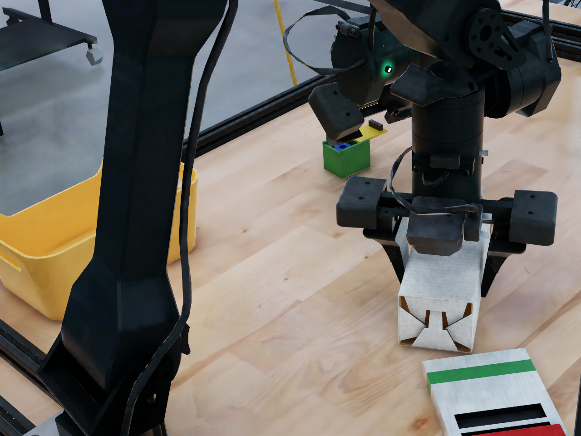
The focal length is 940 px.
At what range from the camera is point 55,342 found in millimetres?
655

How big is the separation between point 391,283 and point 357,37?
0.758ft

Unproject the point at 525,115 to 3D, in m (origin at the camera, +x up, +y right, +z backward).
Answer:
(0.087, 0.198, -0.792)

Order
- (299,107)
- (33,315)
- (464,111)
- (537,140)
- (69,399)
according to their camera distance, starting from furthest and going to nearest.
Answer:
1. (299,107)
2. (537,140)
3. (33,315)
4. (464,111)
5. (69,399)

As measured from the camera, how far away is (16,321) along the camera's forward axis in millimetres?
882

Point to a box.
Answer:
(337, 159)

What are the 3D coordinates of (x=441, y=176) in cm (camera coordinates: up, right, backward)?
(3.3, 11.9, -73.7)

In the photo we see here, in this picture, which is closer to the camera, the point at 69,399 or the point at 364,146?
the point at 69,399

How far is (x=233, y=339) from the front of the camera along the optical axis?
0.836 m

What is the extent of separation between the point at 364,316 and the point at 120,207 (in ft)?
1.090

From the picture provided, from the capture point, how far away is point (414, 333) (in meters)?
0.803

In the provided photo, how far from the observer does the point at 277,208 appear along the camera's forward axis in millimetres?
1022

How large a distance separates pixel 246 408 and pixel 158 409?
14.5 cm

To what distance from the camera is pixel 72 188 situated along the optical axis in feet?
3.210

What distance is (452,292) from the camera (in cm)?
77.8

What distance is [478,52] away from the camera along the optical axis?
2.253 feet

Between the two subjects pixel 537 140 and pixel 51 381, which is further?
pixel 537 140

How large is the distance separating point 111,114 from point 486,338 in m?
0.400
